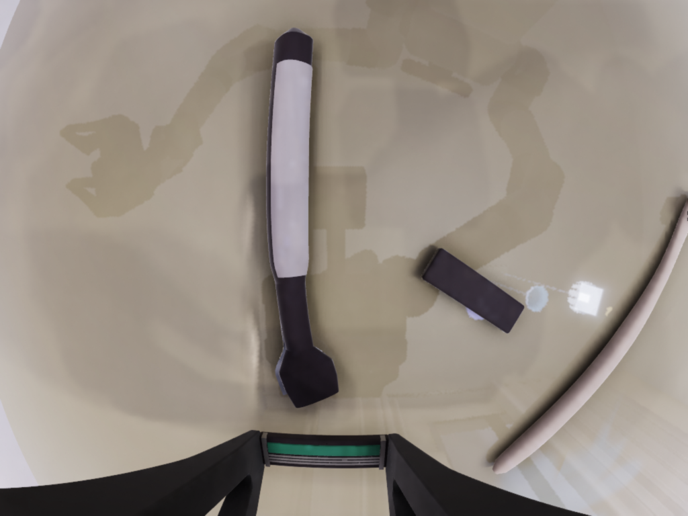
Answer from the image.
Q: Compute the lateral displacement of the toothbrush at 588,384 from the center of the fingertips. Answer in cm. Count right as positive.
A: 10.6
Q: Along the tool's pointing axis, how far past the tip is the razor handle at 292,103? Answer in cm.
A: 0.7
Q: In the image from the wrist camera, what shift lines the gripper up on the razor handle at 292,103? Answer in cm. Count right and down as positive.
A: [-0.9, -10.1]
Q: How far does the TCP still need to travel forward to reach the level of the toothbrush at 588,384? Answer in cm.
A: 1.3
